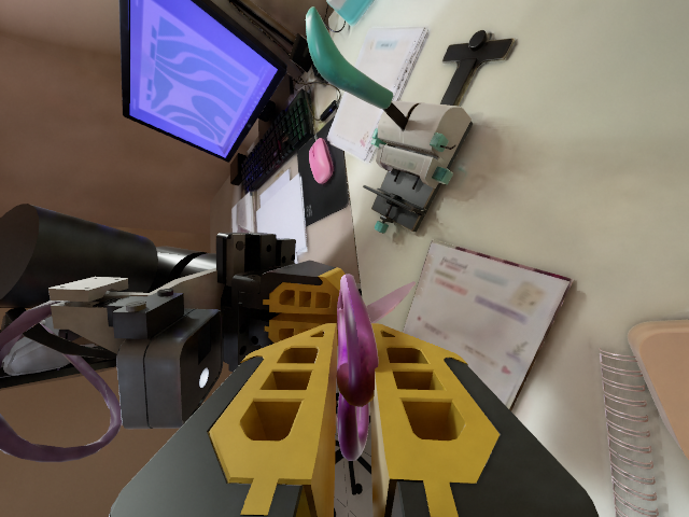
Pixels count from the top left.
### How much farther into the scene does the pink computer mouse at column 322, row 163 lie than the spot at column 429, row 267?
Roughly 17.7 cm.

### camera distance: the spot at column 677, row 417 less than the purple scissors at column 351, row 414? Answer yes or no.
No.

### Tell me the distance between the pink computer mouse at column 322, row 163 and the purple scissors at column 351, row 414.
Roughly 50.8 cm.

